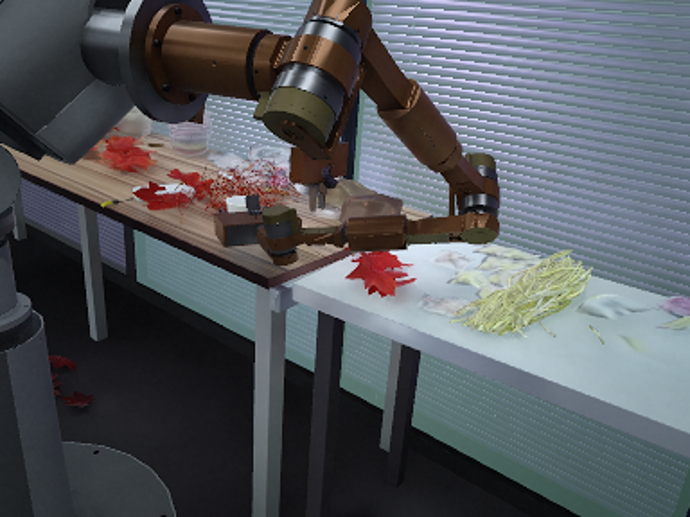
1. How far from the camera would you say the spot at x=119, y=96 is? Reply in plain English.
It's about 0.81 metres away.
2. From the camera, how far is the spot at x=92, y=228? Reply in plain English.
It's about 2.17 metres away.
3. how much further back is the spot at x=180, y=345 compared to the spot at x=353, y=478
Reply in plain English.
0.60 metres behind.
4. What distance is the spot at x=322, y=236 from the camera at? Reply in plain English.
1.02 metres from the camera.
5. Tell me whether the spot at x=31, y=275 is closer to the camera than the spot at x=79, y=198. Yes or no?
No
